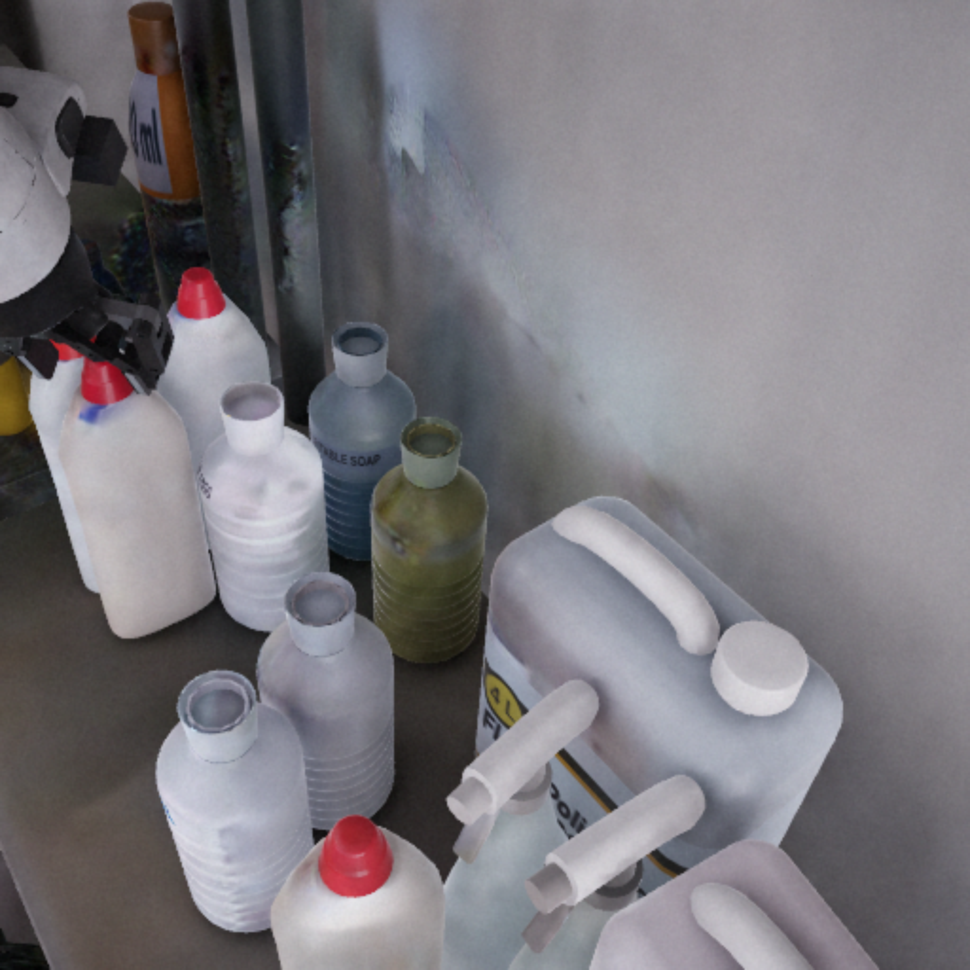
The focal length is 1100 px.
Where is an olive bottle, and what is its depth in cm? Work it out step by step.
Pixel: (436, 576)
Edge pixels: (371, 562), (482, 565)
Span in the image = sqrt((482 - 371)^2 + (565 - 562)^2) = 111 px
Real span ≈ 8.4 cm
Depth = focal length * real span / span in the image = 1100 * 8.4 / 111 = 83.2 cm
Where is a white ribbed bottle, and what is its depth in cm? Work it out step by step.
Pixel: (266, 548)
Edge pixels: (208, 537), (325, 522)
Span in the image = sqrt((325 - 208)^2 + (537 - 522)^2) = 118 px
Real span ≈ 8.9 cm
Depth = focal length * real span / span in the image = 1100 * 8.9 / 118 = 83.0 cm
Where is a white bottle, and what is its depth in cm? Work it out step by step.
Pixel: (141, 586)
Edge pixels: (79, 520), (196, 484)
Span in the image = sqrt((196 - 79)^2 + (520 - 484)^2) = 122 px
Real span ≈ 8.5 cm
Depth = focal length * real span / span in the image = 1100 * 8.5 / 122 = 76.6 cm
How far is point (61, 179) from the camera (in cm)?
55.0
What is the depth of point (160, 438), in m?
0.765
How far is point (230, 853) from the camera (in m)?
0.642
